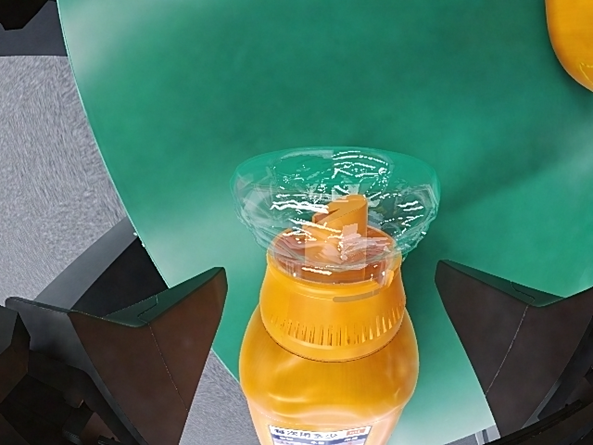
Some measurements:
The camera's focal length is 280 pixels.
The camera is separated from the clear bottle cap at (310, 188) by 6 centimetres.
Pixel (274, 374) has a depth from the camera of 9 centimetres.
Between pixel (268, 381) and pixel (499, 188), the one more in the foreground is pixel (268, 381).
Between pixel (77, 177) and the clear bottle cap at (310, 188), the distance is 123 centimetres.
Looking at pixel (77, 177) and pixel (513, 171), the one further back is pixel (77, 177).
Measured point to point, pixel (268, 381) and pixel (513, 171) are 15 centimetres apart.
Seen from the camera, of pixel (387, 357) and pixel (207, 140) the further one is pixel (207, 140).
